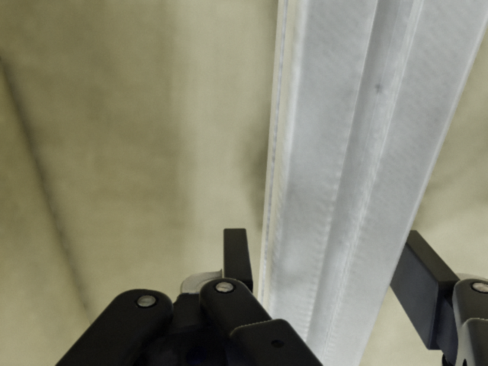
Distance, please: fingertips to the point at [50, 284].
It's 9.6 centimeters.

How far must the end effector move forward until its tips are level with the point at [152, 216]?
The point at [152, 216]: 1.6 centimeters.

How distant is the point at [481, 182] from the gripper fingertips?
roughly 6.3 centimeters

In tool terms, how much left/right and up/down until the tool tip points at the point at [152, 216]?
Shift it 5.9 centimeters left and 0.7 centimeters up.

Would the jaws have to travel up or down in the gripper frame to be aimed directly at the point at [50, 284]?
Move down.

